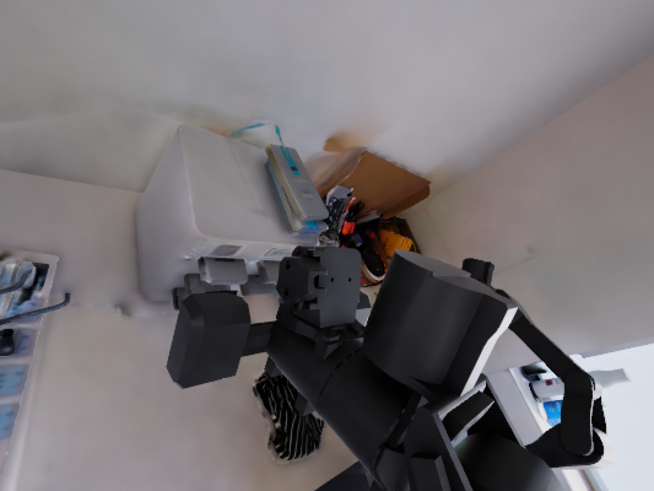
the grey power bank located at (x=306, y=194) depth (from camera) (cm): 49.5
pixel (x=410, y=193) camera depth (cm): 92.9
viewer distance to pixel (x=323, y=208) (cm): 51.1
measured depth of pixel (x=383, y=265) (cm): 93.4
